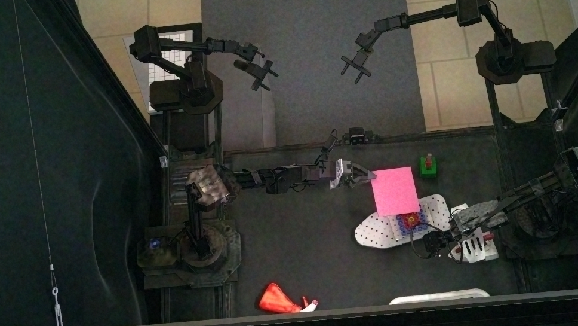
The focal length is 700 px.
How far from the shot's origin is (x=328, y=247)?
2040 mm

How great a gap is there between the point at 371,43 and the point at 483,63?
0.393 m

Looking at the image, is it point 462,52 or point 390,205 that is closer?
point 390,205

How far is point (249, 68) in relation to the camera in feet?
6.821

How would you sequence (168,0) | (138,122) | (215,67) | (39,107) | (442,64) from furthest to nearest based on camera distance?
(168,0) → (442,64) → (215,67) → (138,122) → (39,107)

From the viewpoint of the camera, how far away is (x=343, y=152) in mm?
2144

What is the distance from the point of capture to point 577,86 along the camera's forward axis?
1.878 metres

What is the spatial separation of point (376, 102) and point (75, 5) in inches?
64.32

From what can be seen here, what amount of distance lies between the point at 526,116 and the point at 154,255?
173.4 cm

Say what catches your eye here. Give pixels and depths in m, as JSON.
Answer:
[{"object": "pink rectangular sheet", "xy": [392, 202], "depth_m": 1.923}, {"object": "white toy ironing board", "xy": [377, 227], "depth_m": 2.020}]

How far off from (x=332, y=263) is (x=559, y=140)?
2.519 ft

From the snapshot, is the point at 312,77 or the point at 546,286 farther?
the point at 312,77

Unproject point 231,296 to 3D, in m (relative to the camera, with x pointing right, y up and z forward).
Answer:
(-0.164, -0.382, 2.013)

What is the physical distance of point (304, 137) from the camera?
9.850ft

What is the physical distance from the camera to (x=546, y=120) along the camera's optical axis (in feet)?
6.952

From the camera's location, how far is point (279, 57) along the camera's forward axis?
315.8 centimetres

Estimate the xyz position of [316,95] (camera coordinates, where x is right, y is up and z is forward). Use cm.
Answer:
(12.2, 29.5, 307.1)

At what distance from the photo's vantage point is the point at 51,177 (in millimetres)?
1354
